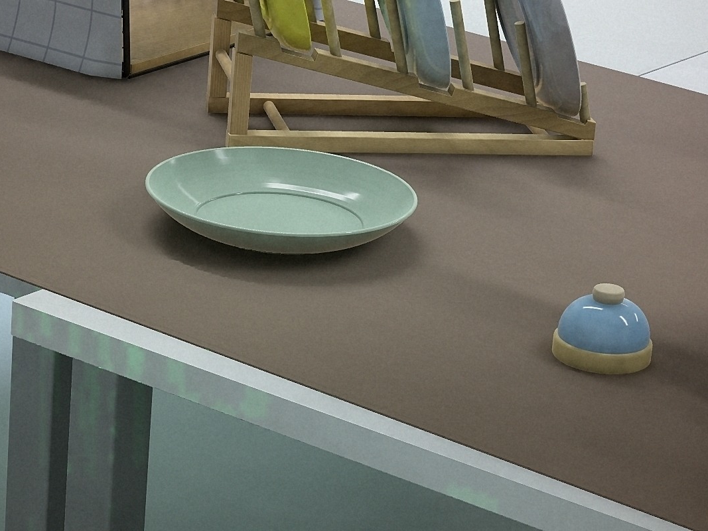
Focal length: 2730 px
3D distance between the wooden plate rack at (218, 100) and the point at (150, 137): 0.09 m
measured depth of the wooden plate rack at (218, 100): 2.23 m
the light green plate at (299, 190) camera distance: 2.04 m
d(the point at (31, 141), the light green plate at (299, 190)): 0.23 m
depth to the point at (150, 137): 2.16 m
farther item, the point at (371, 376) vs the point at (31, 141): the point at (31, 141)
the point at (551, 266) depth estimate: 1.95 m
